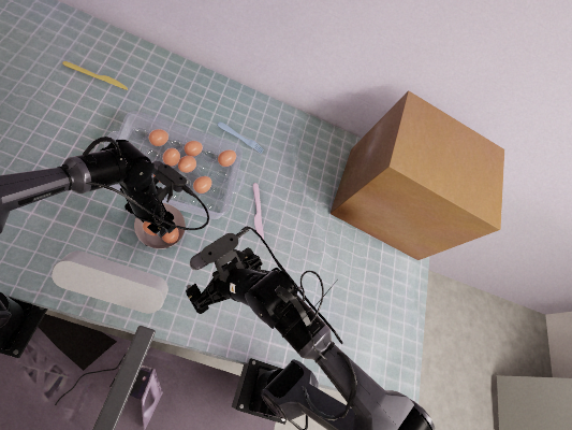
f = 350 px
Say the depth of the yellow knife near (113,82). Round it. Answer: Roughly 98 centimeters.
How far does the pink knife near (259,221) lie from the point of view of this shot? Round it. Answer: Roughly 98 centimeters.
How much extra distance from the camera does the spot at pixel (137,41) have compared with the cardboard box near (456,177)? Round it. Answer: Roughly 17 centimeters.
